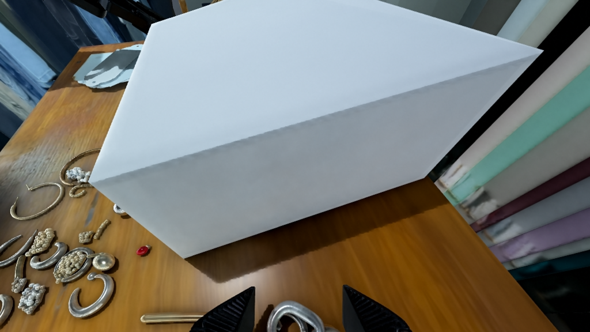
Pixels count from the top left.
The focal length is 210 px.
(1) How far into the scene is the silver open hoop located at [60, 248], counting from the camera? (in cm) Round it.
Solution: The estimated depth of the silver open hoop located at [60, 248] from the camera is 20 centimeters.
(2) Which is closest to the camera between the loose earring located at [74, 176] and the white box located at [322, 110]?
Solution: Of the loose earring located at [74, 176] and the white box located at [322, 110], the lower depth value goes to the white box.
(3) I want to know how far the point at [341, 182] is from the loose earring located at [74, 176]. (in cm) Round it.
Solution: The segment joining the point at [341, 182] and the loose earring located at [74, 176] has a length of 31 centimeters.
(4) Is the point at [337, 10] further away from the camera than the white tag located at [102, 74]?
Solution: No
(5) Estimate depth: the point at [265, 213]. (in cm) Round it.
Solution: The point at [265, 213] sits 18 centimeters from the camera.
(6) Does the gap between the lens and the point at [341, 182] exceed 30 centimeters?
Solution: No
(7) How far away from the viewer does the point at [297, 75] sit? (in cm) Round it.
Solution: From the lens, the point at [297, 75] is about 14 centimeters away.
